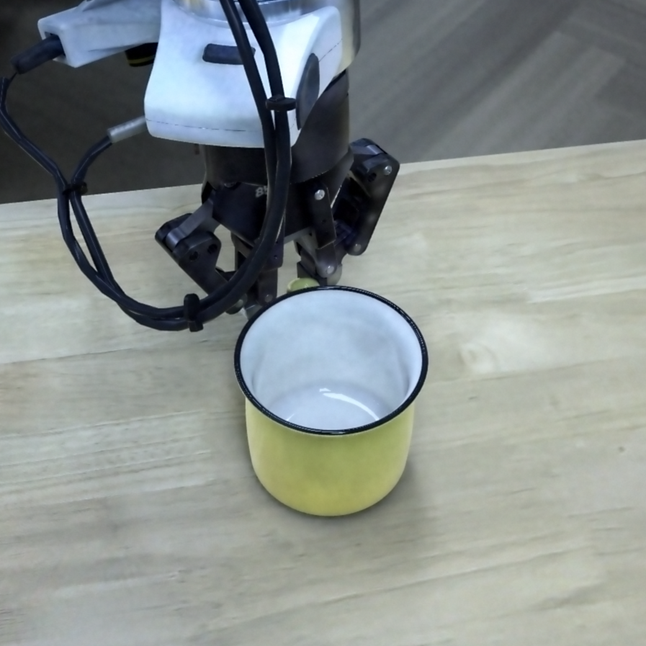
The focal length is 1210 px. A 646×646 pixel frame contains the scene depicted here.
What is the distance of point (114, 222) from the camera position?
2.570 ft

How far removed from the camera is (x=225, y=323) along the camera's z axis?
28.62 inches

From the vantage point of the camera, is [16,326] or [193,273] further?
[16,326]

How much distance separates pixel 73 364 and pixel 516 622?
0.956 feet

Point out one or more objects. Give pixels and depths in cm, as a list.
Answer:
- yellow mug (369, 361): 65.6 cm

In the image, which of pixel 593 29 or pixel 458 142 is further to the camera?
pixel 593 29

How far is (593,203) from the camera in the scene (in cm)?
80.1

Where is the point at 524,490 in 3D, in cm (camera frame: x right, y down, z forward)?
(10.9, 9.0, 65.0)

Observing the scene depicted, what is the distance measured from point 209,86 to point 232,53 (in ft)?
0.060

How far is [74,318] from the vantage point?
2.389 feet

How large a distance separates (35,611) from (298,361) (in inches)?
7.40

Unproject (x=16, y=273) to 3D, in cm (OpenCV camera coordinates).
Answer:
(-19.1, -3.1, 75.3)

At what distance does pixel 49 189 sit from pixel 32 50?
1274mm

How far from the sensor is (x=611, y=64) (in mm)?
2051

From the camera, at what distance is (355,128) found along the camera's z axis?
193.1 cm

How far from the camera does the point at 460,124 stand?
1940mm

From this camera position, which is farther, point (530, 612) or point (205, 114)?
point (530, 612)

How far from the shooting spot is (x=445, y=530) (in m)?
0.633
